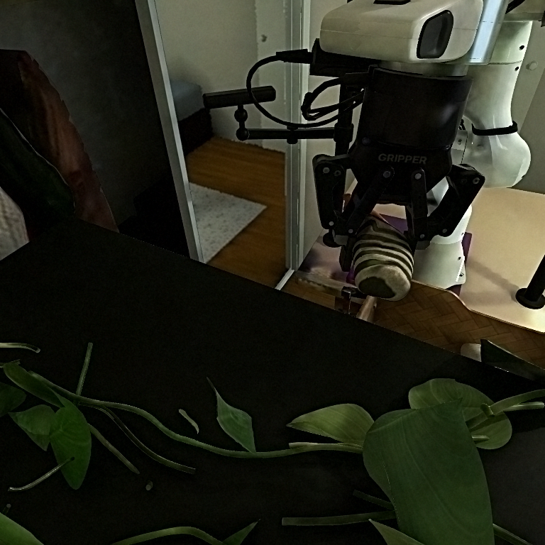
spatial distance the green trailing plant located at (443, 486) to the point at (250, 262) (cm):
184.6
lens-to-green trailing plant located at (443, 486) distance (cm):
23.1
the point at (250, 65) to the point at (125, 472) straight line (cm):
153.8
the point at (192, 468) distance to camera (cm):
29.9
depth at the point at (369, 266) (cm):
32.8
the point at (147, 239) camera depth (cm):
204.5
